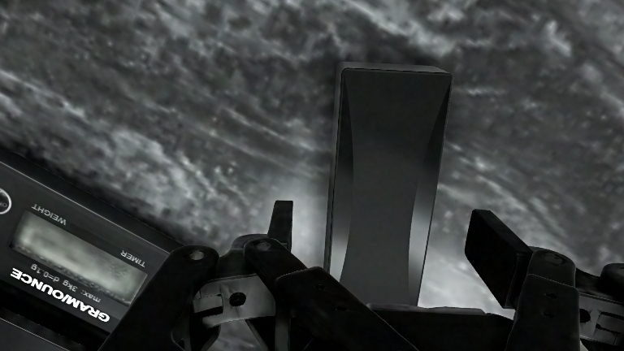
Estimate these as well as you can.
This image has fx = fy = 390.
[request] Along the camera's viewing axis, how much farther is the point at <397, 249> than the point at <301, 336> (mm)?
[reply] 74
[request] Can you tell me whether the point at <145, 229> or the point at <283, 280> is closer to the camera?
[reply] point at <283, 280>
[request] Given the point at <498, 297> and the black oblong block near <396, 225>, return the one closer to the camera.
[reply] point at <498, 297>
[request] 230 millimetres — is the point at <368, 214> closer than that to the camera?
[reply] yes
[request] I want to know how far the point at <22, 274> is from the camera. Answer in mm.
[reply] 194
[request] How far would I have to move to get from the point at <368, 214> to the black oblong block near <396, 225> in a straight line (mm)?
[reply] 14
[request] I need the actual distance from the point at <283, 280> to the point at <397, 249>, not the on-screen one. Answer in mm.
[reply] 90
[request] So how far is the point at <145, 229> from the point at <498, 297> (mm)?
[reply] 160
